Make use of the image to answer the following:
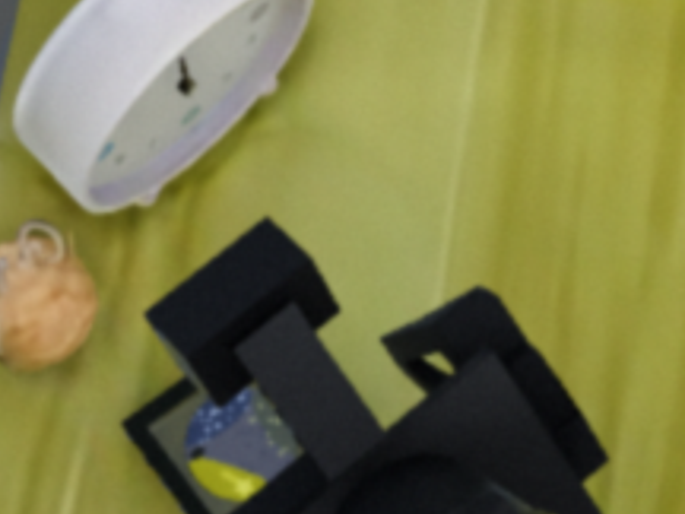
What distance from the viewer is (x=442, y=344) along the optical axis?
2.229 ft

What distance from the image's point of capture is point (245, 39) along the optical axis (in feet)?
2.980

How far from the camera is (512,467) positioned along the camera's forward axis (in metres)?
0.656

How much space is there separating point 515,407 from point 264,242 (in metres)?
0.093

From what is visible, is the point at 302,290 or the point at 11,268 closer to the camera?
the point at 302,290

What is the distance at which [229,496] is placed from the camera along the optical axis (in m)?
0.904

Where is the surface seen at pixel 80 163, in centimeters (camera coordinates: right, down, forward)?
(-9.5, -3.4, 85.1)

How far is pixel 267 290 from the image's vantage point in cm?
60.2

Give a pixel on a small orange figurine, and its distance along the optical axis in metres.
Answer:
(26, 328), 0.890 metres

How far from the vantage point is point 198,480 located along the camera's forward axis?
0.907 metres

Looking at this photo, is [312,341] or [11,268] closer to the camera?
[312,341]

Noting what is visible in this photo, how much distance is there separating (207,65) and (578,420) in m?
0.275

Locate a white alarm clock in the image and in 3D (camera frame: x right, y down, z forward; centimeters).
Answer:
(109, 118), at (-8.3, -5.0, 83.5)

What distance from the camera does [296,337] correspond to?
605 millimetres

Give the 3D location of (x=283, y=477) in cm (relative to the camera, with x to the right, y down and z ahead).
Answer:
(-1.6, 6.2, 65.6)

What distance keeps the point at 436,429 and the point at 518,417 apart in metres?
0.026

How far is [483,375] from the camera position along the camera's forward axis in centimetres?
64.6
